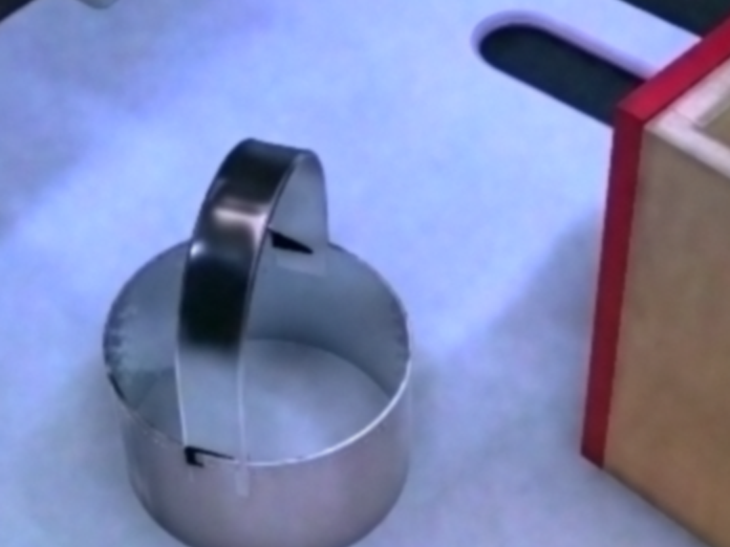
**What's the distance to the metal round cutter at (158, 319) from the camera position, in cm? Tell me briefly.**
Depth: 32.0 cm.

**What depth does the camera see the spot at pixel (24, 466) at, in cm? Tell me briefly.**
Roughly 31.7 cm from the viewpoint.

**Depth reading at the spot at pixel (202, 491), in cm? Tell me briefly.**
I'd say 28.7 cm.

**If you measured straight from the spot at pixel (24, 466) to the metal round cutter at (158, 319) with a ruler, what would you get, in cm? Tell me briefly.**
They're about 3.8 cm apart.

**If I drew a straight line from the spot at pixel (202, 491) to the spot at pixel (460, 428), how long would it be, in cm? Tell me briefly.**
The distance is about 6.0 cm.

